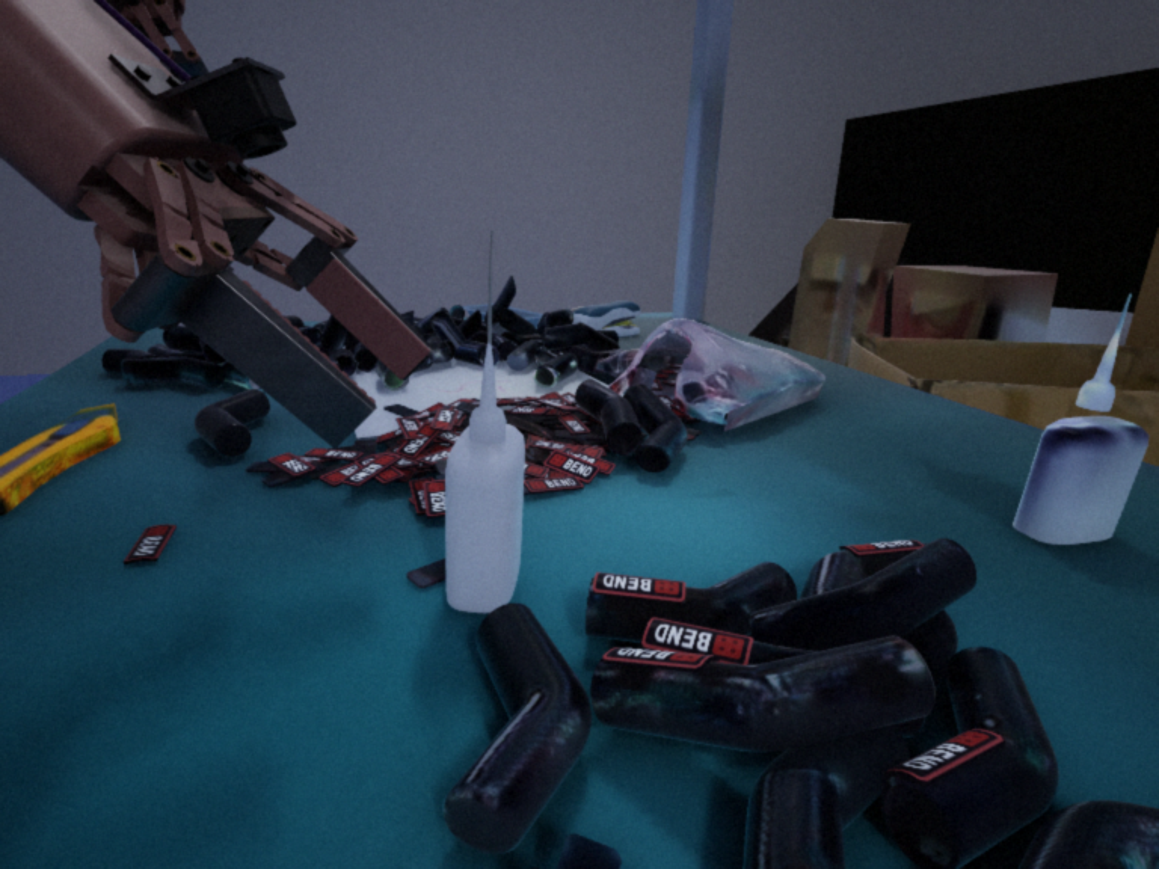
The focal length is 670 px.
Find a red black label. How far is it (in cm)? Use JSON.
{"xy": [592, 462], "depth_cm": 41.8}
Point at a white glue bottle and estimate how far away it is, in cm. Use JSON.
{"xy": [492, 471], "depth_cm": 24.8}
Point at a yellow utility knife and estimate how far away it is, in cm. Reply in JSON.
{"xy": [77, 432], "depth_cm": 42.4}
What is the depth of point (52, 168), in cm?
19.9
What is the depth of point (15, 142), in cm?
19.7
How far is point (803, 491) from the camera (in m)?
0.401
